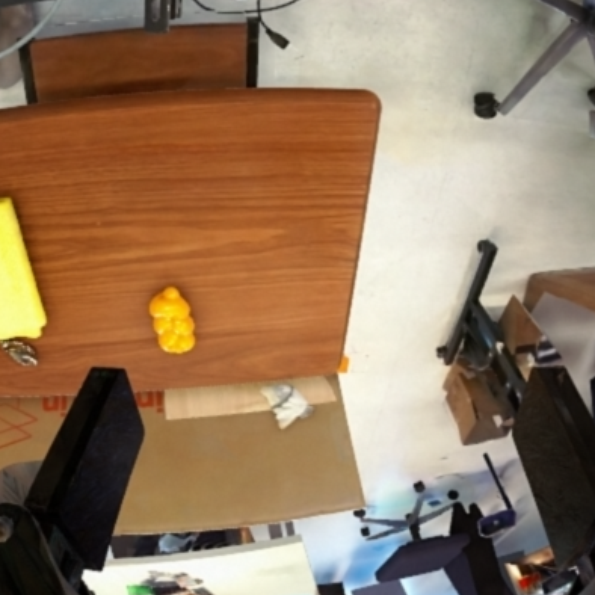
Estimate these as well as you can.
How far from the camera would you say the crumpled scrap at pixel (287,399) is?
23.1 inches
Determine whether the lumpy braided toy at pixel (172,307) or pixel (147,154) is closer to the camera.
Pixel (147,154)
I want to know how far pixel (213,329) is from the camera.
20.2 inches
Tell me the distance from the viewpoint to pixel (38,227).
15.6 inches
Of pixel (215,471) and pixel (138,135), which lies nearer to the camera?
Pixel (138,135)
